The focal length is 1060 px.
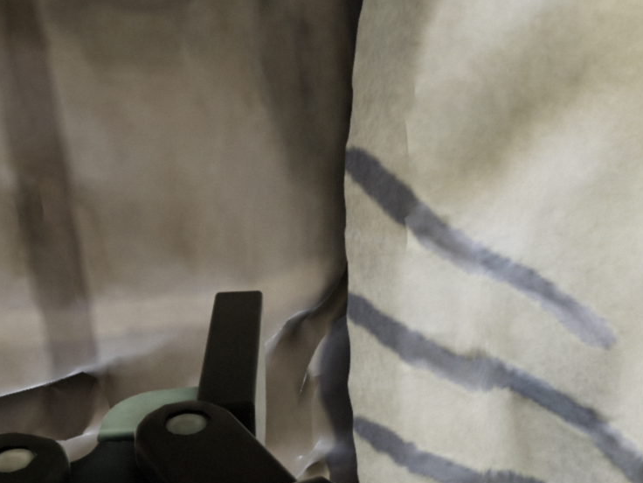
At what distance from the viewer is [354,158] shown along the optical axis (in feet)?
0.693

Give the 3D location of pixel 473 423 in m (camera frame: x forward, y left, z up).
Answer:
(0.231, -0.033, -0.039)

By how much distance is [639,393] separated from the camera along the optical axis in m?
0.235

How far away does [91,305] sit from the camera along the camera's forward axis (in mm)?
208

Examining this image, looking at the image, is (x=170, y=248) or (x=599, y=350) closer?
(x=170, y=248)

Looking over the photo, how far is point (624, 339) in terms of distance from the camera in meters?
0.227

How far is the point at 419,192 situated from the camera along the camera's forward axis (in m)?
0.202

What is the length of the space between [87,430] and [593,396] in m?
0.112

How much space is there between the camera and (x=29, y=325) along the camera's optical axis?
0.209 m

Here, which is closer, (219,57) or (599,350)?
(219,57)

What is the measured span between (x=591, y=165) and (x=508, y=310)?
0.140 feet

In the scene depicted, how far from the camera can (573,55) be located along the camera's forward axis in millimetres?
204

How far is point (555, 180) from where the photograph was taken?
212 millimetres

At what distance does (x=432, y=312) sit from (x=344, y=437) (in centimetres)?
5.7

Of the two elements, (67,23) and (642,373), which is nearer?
(67,23)

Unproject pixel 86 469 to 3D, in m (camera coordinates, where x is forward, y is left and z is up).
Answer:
(0.121, 0.027, -0.026)

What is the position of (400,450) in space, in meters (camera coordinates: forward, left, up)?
(0.231, -0.017, -0.045)

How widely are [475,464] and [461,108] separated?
0.083 meters

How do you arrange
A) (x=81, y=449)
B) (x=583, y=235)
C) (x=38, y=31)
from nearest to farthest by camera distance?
(x=38, y=31) < (x=583, y=235) < (x=81, y=449)

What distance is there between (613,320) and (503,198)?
42 mm

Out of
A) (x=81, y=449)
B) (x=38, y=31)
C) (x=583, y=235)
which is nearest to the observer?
(x=38, y=31)

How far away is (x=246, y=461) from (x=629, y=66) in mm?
129

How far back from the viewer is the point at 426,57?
19.6 centimetres
